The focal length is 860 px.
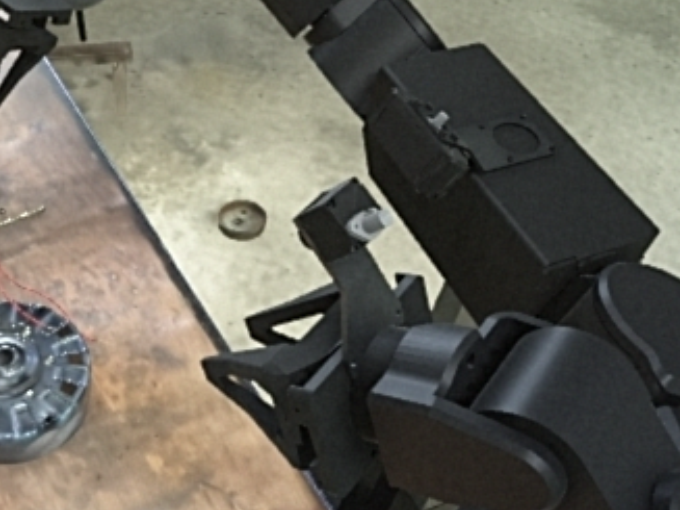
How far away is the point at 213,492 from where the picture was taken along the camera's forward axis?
682 mm

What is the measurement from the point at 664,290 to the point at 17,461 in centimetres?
52.3

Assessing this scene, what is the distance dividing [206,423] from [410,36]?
41.4cm

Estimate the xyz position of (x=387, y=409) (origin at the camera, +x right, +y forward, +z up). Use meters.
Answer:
(0.020, 0.364, -0.065)

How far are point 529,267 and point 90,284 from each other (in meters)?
0.397

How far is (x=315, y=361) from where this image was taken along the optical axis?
0.394 m

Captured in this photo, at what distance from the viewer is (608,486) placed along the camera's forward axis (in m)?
0.340

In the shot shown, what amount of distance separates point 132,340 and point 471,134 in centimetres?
34.7

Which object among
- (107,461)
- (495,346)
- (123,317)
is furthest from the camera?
(123,317)

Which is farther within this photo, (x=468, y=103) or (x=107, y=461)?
(x=468, y=103)

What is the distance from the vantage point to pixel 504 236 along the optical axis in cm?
71.4

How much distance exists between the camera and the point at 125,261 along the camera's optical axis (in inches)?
32.56

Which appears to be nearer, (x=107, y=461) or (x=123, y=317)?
(x=107, y=461)

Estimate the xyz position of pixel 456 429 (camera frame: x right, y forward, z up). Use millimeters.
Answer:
(46, 347, -70)

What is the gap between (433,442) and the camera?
1.179 feet

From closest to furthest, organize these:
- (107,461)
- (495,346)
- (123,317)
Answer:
(495,346) < (107,461) < (123,317)

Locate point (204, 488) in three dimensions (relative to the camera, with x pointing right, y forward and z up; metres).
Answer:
(-0.110, 0.682, -0.191)

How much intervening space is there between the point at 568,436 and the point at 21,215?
65.3 centimetres

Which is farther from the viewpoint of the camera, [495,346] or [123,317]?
[123,317]

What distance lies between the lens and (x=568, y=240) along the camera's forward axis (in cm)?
70.1

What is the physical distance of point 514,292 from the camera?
28.29 inches

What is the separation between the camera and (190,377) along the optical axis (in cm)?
75.1

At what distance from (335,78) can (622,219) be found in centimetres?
30.4
